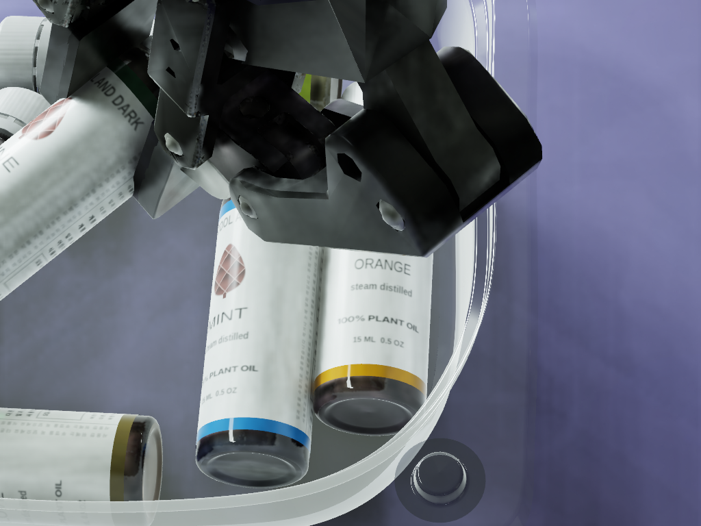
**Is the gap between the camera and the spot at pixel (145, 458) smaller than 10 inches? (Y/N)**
N

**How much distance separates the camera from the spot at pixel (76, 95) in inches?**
15.3 inches

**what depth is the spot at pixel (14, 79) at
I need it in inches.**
17.9 inches

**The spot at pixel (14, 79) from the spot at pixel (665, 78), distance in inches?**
5.9 inches

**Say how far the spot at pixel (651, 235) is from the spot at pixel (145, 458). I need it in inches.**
4.9 inches

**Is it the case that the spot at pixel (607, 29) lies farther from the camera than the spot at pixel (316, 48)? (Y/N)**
Y

